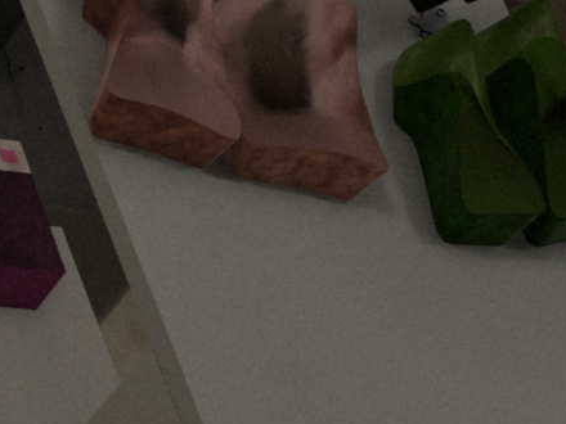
Range to the pink block located at <273, 12>, in meters? Answer in a sentence.
Answer:
Its depth is about 2.39 meters.
Which one is closer up, point <27, 156> or point <556, 34>? Tell me briefly.
Answer:
Should be point <556, 34>.
What's the z-distance of the green block located at <485, 165> from the camera, in meters? Tell me briefly.
Answer:
Approximately 2.39 meters.
does point <125, 10> exceed 3 meters in distance from the camera
True or false?
Answer:
false
Along the viewing direction, how far away is point <483, 70>, in meters? Tell me briefly.
Answer:
Approximately 2.47 meters.
Work out how far point <503, 237> is from the camera's viewpoint. In meters, please. Tell me briefly.
Answer:
About 2.41 meters from the camera.
How far back from the lens is point <501, 228>, in meters? Tell me briefly.
Answer:
Somewhere near 2.40 meters.
